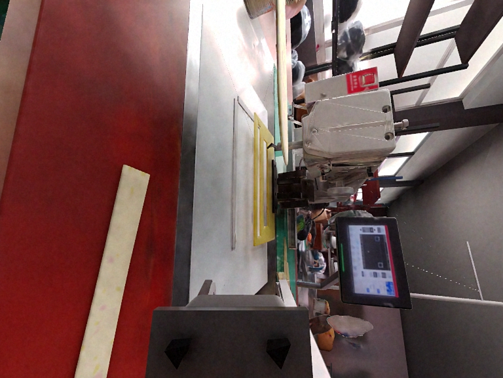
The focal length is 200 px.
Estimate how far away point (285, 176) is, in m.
0.491
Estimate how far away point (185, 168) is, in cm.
22.9
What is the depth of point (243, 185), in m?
0.373
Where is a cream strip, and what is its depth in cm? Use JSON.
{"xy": [126, 193], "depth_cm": 15.9}
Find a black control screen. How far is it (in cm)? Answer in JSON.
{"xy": [359, 237], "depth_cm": 49.2}
